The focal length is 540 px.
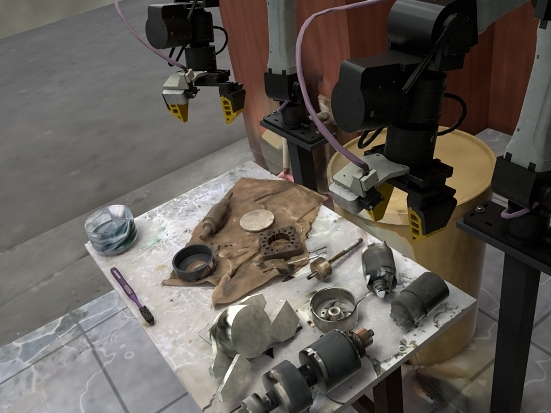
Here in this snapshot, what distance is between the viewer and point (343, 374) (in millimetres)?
678

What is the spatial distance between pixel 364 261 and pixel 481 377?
1.906ft

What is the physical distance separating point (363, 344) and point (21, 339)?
1.234 metres

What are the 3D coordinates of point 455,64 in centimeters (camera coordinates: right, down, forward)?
(18.5, -14.6, 55.3)

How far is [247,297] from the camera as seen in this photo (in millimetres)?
788

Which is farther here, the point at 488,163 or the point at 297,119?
the point at 297,119

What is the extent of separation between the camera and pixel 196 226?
1053mm

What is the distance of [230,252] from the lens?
96.9 centimetres

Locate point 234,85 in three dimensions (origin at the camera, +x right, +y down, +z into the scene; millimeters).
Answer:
(-77, -227, 1008)

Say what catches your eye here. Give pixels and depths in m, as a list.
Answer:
- dark grey ring [197,275]: 0.909 m
- motor armature assembly [318,359]: 0.672 m
- pale metal housing [242,328]: 0.726 m
- brown square metal stator [290,230]: 0.968 m
- round translucent container [110,221]: 1.074 m
- dark grey solenoid [436,288]: 0.763 m

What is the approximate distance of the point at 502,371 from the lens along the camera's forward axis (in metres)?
1.039

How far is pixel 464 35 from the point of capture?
0.533 m

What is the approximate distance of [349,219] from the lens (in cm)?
109.1

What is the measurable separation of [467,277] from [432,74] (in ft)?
2.183

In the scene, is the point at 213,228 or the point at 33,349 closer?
the point at 213,228

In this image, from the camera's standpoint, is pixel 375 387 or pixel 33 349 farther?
pixel 33 349

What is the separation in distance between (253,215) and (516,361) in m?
0.561

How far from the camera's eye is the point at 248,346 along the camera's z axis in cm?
72.7
